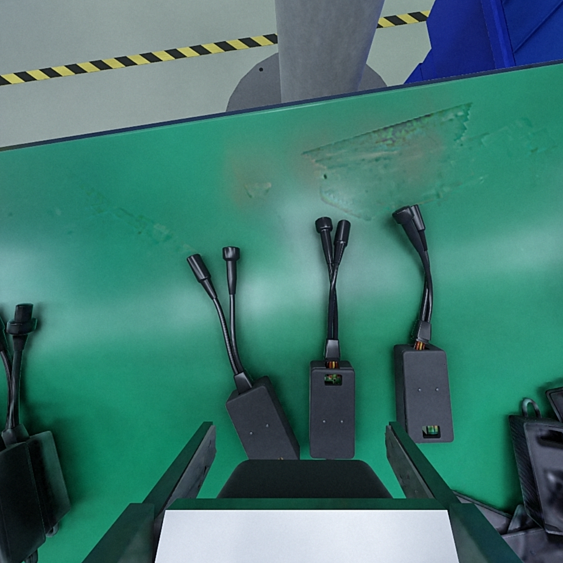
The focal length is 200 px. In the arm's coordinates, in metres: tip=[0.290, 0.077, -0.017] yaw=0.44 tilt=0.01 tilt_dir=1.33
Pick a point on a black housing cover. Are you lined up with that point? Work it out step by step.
Black housing cover: at (340, 405)
Going straight down, the gripper lands at: (299, 366)
Gap right in the picture ≈ 0.031 m
Gap up in the picture ≈ -0.023 m
Picture right, in the arm's axes = (cos(yaw), sin(yaw)) = (cos(0.44), sin(0.44)) = (0.905, 0.426)
Picture up, in the arm's axes = (-sin(yaw), cos(yaw)) = (-0.426, 0.905)
Move = gap right × picture right + gap up × picture up = 0.031 × (0.905, 0.426) + (-0.023) × (-0.426, 0.905) = (0.038, -0.008) m
Goal = tip + move = (0.290, 0.077) + (0.038, -0.008) = (0.328, 0.069) m
Length of the move = √(0.038² + (-0.008)²) = 0.039 m
Lined up (within 0.02 m)? 0.039 ≥ 0.02, so no
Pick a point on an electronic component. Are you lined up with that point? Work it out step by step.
Electronic component: at (325, 231)
Going straight down, the gripper lands at: (299, 366)
Gap right in the picture ≈ 0.021 m
Gap up in the picture ≈ 0.115 m
Picture right, in the arm's axes = (cos(yaw), sin(yaw)) = (cos(0.44), sin(0.44)) = (0.905, 0.426)
Picture up, in the arm's axes = (-sin(yaw), cos(yaw)) = (-0.426, 0.905)
Move = gap right × picture right + gap up × picture up = 0.021 × (0.905, 0.426) + 0.115 × (-0.426, 0.905) = (-0.030, 0.113) m
Goal = tip + move = (0.290, 0.077) + (-0.030, 0.113) = (0.260, 0.190) m
Length of the move = √((-0.030)² + 0.113²) = 0.117 m
Lined up (within 0.02 m)? 0.117 ≥ 0.02, so no
